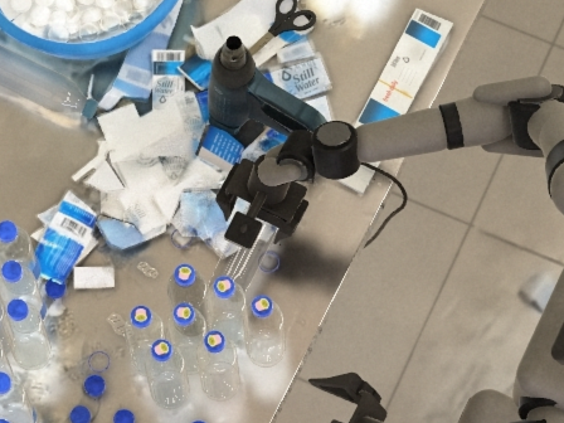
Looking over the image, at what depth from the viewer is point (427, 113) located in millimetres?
3668

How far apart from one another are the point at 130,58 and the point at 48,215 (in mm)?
274

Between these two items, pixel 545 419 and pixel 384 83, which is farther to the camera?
pixel 384 83

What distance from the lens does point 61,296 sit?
3.886m

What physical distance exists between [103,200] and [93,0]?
0.987 feet

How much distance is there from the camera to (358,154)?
367.0 cm

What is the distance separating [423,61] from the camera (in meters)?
4.001

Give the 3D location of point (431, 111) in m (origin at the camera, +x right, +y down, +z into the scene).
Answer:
(0.203, -0.136, 3.671)

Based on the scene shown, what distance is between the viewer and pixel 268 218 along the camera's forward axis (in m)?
3.795

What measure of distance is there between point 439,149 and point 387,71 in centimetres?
34.7

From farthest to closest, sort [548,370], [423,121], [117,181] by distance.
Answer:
1. [117,181]
2. [423,121]
3. [548,370]

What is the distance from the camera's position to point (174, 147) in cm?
395.6

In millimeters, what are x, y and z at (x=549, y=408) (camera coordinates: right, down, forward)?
(333, 245, 3360)

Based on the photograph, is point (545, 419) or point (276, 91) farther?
point (276, 91)

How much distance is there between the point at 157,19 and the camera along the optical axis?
12.905 ft

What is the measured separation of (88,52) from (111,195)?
21.2cm

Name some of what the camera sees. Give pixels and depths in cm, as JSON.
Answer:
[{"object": "large label scrap", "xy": [249, 24], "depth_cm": 403.1}, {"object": "plain water bottle", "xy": [25, 335], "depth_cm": 370.5}, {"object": "white label scraps", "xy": [139, 134], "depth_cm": 396.5}, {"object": "dark teal heat gun", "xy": [228, 72], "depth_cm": 377.9}]

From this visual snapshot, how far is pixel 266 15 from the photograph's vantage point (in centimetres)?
403.6
